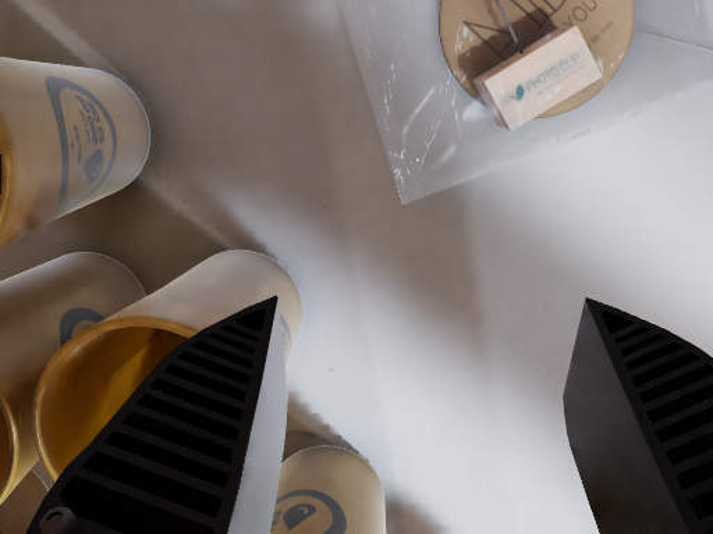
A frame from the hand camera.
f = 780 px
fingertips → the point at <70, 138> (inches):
6
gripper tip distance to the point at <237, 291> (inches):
6
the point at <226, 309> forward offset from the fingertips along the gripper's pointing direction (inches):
4
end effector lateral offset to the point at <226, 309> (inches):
2 to the left
